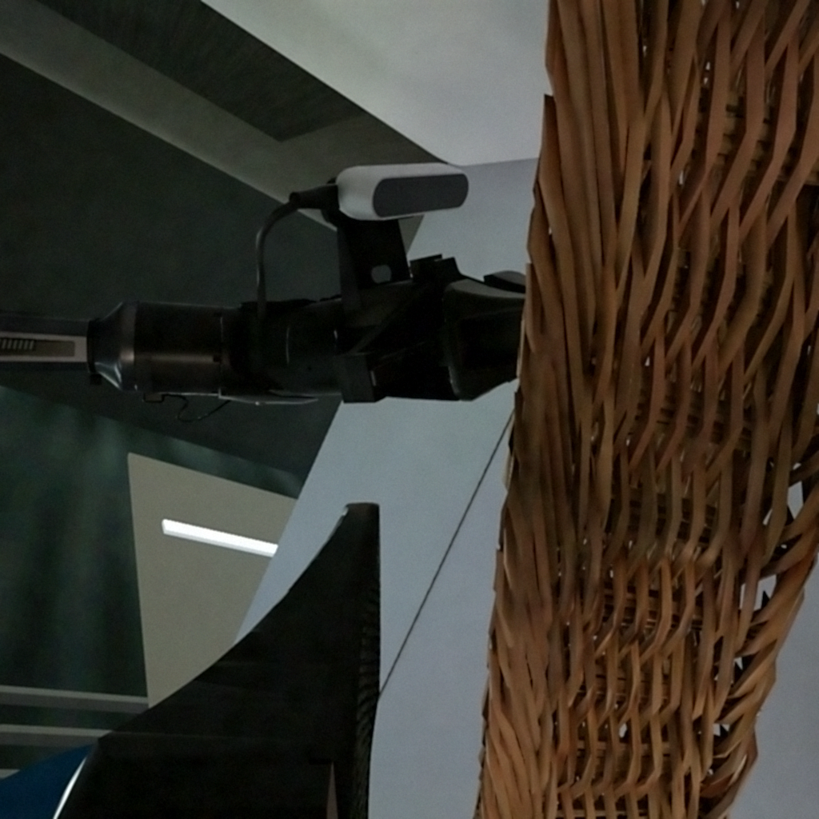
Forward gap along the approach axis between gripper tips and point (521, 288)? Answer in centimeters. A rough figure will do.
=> 20 cm
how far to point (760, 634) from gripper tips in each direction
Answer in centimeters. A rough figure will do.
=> 4 cm right; 3 cm down; 1 cm forward
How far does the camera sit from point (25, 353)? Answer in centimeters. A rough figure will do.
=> 36 cm
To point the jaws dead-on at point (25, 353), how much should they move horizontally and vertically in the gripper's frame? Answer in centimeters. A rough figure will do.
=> 26 cm left; 5 cm down
